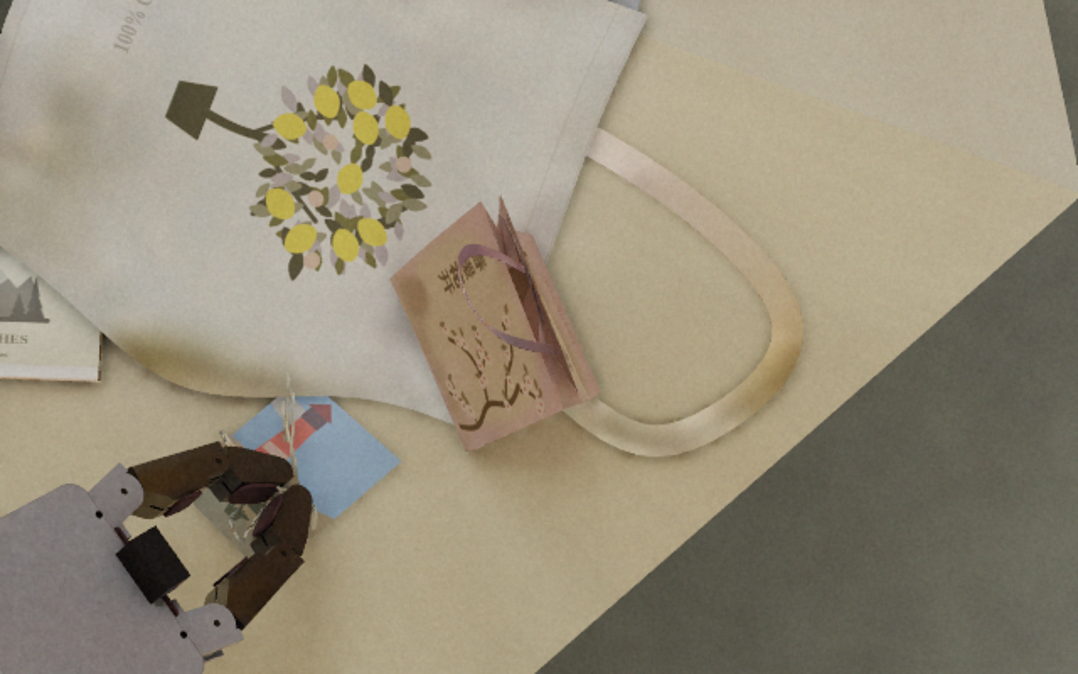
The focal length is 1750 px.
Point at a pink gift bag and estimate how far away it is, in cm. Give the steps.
Position in the image: (475, 359)
Edge pixels: (448, 227), (534, 422)
Size in pixels = √((534 - 448)² + (422 - 227)²) = 213 px
Physical size ≈ 14.9 cm
Distance from the camera = focal length × physical size / size in pixels = 1750 × 14.9 / 213 = 122.4 cm
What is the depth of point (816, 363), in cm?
138.5
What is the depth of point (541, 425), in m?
1.37
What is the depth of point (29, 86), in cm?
135.8
